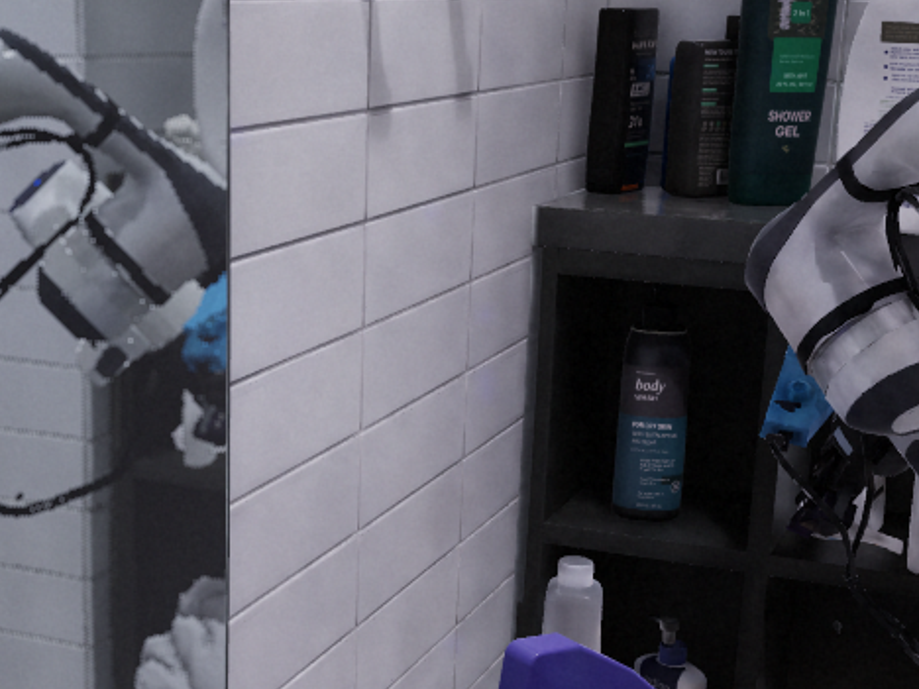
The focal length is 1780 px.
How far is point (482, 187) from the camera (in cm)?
143.9
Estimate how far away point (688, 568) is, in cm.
180.1
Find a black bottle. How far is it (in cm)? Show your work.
Position in the image: (611, 99)
Edge pixels: (616, 170), (630, 6)
Span in pixels = √((630 − 616)² + (170 − 6)²) = 165 px
Physical span ≈ 14.5 cm
Depth = focal length × physical span ÷ span in pixels = 1780 × 14.5 ÷ 165 = 156.4 cm
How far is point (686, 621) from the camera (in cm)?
181.7
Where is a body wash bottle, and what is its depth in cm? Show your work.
Position in the image: (652, 460)
Edge pixels: (645, 519), (660, 330)
Span in pixels = √((660 − 645)² + (519 − 330)²) = 190 px
Physical span ≈ 17.6 cm
Depth = focal length × physical span ÷ span in pixels = 1780 × 17.6 ÷ 190 = 164.9 cm
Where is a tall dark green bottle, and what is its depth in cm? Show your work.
Position in the image: (772, 138)
Edge pixels: (738, 54), (830, 61)
Span in pixels = √((830 − 738)² + (61 − 54)²) = 92 px
Physical span ≈ 8.2 cm
Depth = focal length × physical span ÷ span in pixels = 1780 × 8.2 ÷ 92 = 158.7 cm
